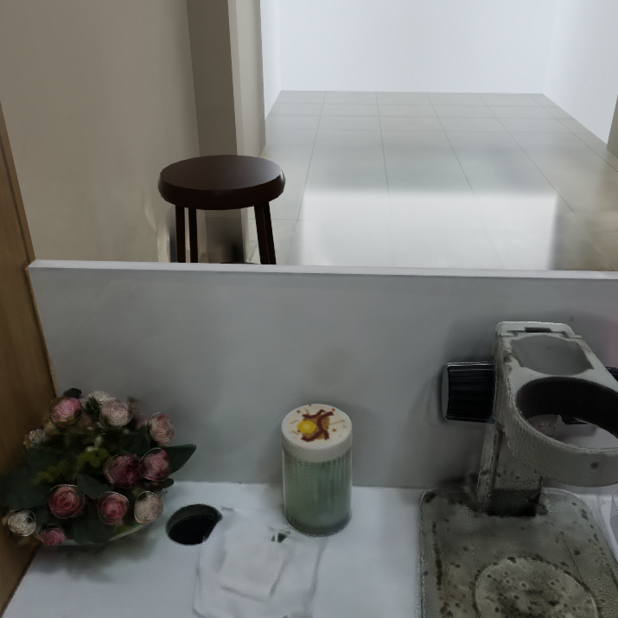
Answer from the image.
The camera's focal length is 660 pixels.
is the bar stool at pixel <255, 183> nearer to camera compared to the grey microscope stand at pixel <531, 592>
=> no
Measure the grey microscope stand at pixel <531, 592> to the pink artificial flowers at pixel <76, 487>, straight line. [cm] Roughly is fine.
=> 39
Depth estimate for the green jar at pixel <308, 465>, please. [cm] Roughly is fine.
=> 59
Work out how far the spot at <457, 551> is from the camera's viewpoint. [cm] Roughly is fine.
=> 58
